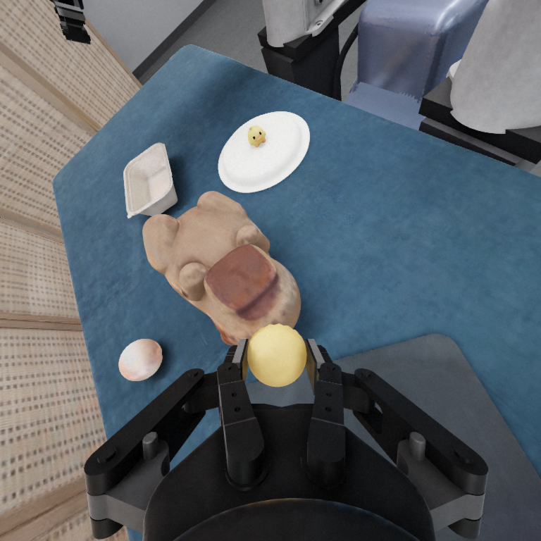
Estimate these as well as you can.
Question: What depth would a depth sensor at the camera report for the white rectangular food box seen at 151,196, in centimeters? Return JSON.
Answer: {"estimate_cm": 51.2}

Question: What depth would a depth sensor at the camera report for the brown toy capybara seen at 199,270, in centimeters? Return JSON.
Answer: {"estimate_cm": 21.4}

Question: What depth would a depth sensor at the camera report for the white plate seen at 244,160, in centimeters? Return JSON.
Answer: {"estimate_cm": 41.2}

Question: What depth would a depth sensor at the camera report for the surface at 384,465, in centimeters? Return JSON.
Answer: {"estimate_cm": 7.0}

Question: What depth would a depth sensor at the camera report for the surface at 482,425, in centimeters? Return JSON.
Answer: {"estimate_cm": 20.0}

